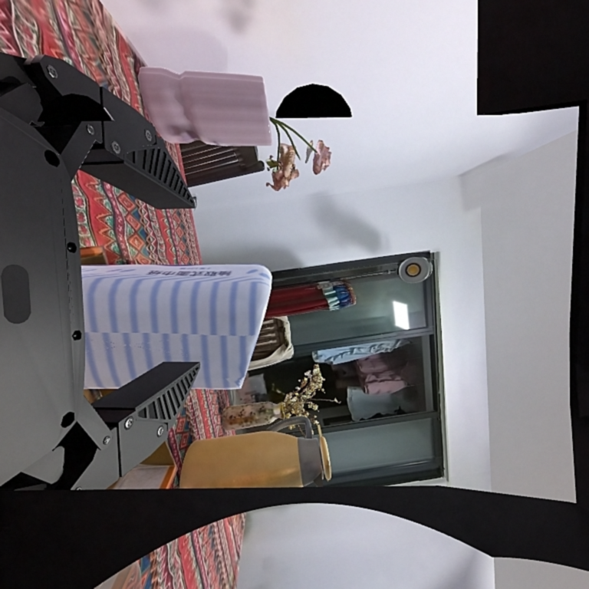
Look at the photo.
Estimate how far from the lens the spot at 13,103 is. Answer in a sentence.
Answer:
That's 2.7 inches.
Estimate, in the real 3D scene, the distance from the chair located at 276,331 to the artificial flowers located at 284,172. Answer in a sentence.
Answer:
I'd say 48.1 inches.
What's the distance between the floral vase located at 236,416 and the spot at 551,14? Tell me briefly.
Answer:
Around 33.8 inches.
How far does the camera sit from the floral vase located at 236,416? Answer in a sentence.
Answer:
I'd estimate 29.6 inches.
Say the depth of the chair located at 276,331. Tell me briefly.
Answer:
Roughly 69.8 inches from the viewpoint.
